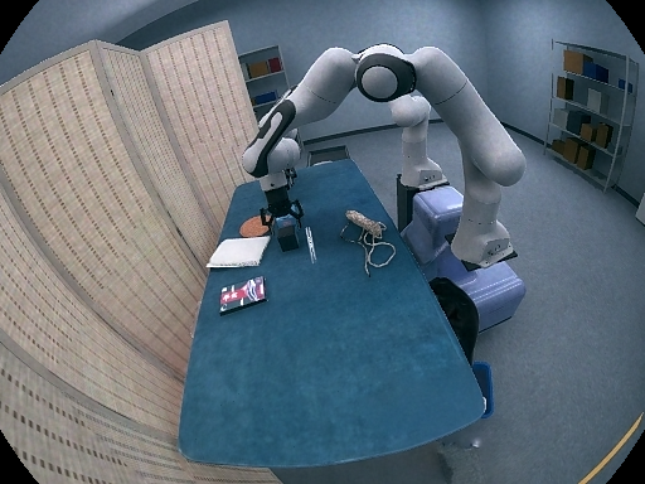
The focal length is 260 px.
**Question:** The spot at 51,188 — depth?
A: 6.5 cm
B: 24.2 cm
C: 12.6 cm
D: 46.8 cm
**Answer:** D

**Question:** Which is closer: the white spiral notebook near 238,250, the spot at 405,380?
A: the spot at 405,380
B: the white spiral notebook near 238,250
**Answer:** A

**Question:** For the spot at 190,193 and the spot at 90,298, whose distance to the camera is larger?
A: the spot at 90,298
B: the spot at 190,193
**Answer:** B

**Question:** The spot at 182,264 vs the small speaker near 286,240: is the first one nearer the camera?
A: No
B: Yes
**Answer:** A

**Question:** Which has the lower depth value, the spot at 101,149 or the spot at 392,67?
A: the spot at 392,67
B: the spot at 101,149
**Answer:** A

**Question:** Between the white spiral notebook near 238,250 and the small speaker near 286,240, how far is it?
A: 20.7 cm
B: 42.3 cm
C: 10.1 cm
**Answer:** A

**Question:** Give me the direct distance from the spot at 190,193 to the spot at 51,188.
A: 136.8 cm
B: 84.5 cm
**Answer:** B

